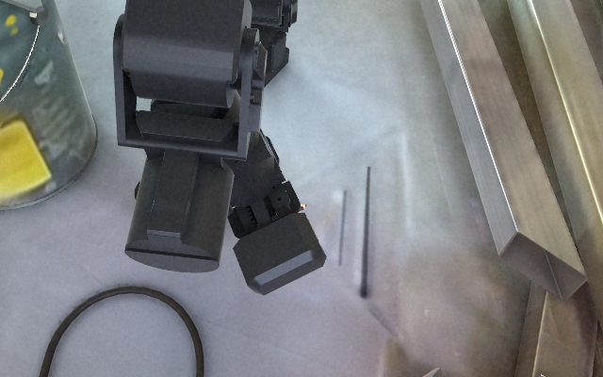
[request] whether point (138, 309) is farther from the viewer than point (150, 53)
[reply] Yes.
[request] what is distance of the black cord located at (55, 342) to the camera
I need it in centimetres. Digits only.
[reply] 50.8
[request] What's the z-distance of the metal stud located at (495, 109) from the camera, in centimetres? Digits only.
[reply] 58.1
